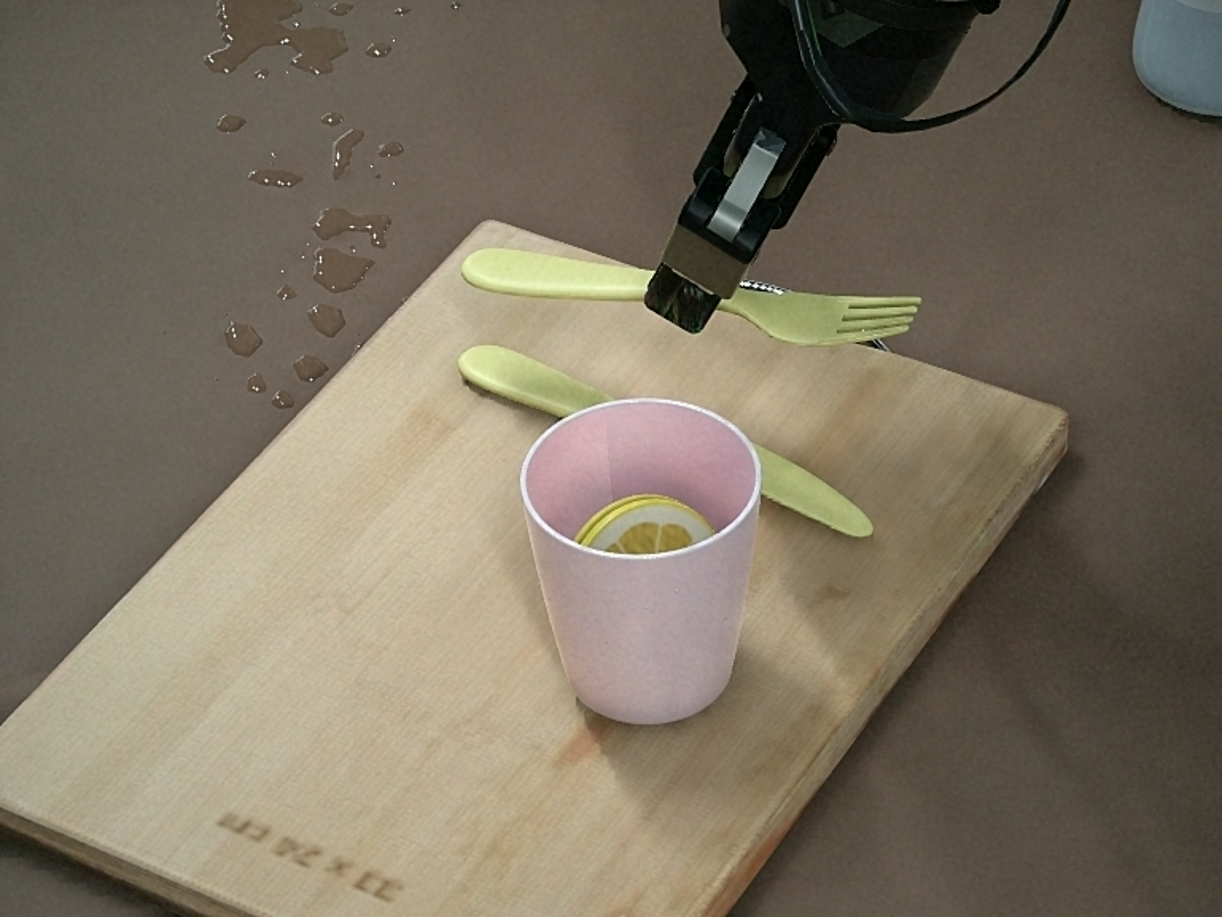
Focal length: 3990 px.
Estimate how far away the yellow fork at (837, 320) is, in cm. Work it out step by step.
Actual size ≈ 6.0 cm
Edge pixels: (733, 314), (905, 324)
Size in the image = √((905 - 733)² + (324 - 314)²) = 172 px
Distance = focal length · actual size / size in the image = 3990 · 6.0 / 172 = 139.2 cm
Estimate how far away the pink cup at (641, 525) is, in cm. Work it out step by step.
Actual size ≈ 10.4 cm
Edge pixels: (641, 398), (641, 724)
Size in the image = 724 - 398 = 326 px
Distance = focal length · actual size / size in the image = 3990 · 10.4 / 326 = 127.3 cm
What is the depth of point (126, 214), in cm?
152.4
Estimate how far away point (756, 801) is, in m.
1.256
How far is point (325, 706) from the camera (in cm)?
129.6
